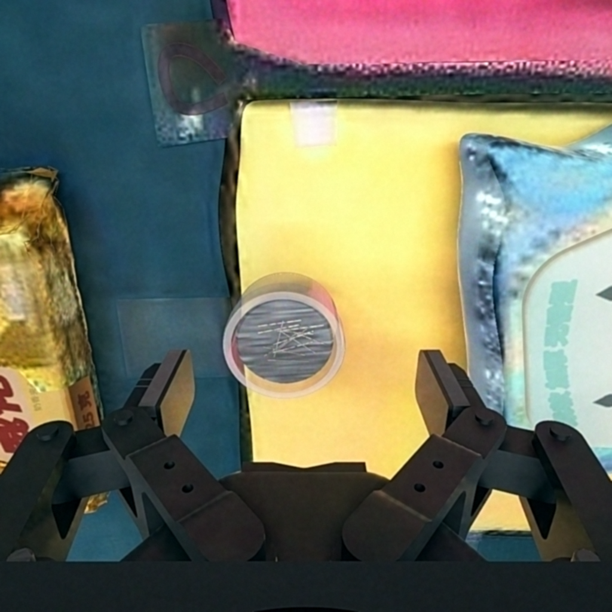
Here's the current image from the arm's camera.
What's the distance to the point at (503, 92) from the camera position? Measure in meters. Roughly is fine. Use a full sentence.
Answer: The point at (503, 92) has a depth from the camera of 0.22 m.
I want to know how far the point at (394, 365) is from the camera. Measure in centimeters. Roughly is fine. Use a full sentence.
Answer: The distance between the lens and the point at (394, 365) is 28 cm.
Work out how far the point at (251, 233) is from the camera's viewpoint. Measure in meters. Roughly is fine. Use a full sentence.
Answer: The camera sees the point at (251, 233) at a depth of 0.25 m.
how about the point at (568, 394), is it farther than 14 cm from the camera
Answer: Yes
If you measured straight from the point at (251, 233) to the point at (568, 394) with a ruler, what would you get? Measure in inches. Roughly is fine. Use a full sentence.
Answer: Between the point at (251, 233) and the point at (568, 394), the distance is 7 in.
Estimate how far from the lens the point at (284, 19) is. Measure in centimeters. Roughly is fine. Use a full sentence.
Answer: The z-distance from the camera to the point at (284, 19) is 21 cm.
